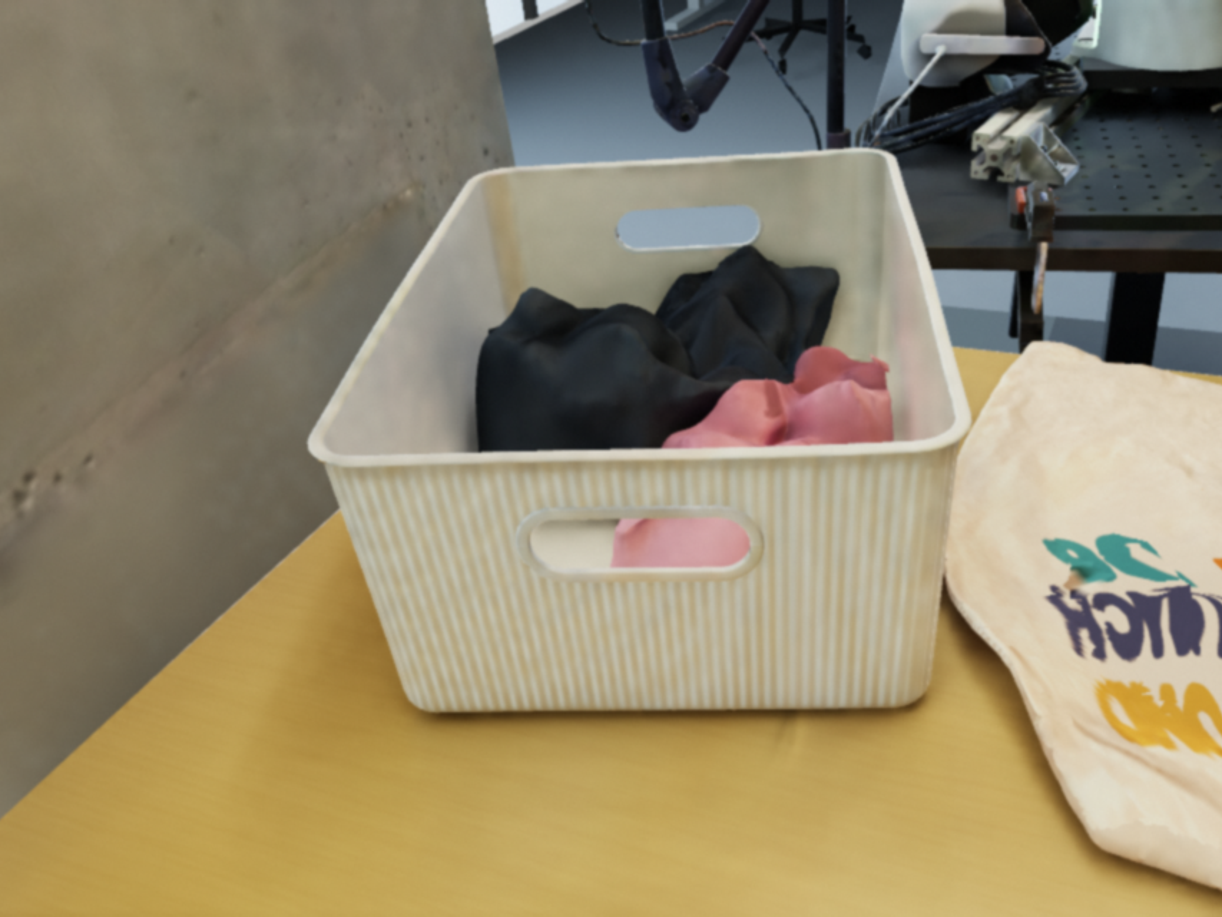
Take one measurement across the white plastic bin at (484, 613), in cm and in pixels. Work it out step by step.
Real span ≈ 29.2 cm
Edges: (308, 439), (969, 425)
Span in the image = sqrt((969 - 308)^2 + (439 - 425)^2) = 661 px
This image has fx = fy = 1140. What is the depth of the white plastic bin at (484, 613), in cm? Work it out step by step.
Depth = focal length * real span / span in the image = 1140 * 29.2 / 661 = 50.4 cm
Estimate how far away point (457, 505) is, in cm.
49.5
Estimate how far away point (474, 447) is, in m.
0.736
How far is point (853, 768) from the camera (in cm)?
53.2
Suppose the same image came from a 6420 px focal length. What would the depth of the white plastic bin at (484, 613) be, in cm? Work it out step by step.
Depth = focal length * real span / span in the image = 6420 * 29.2 / 661 = 283.6 cm
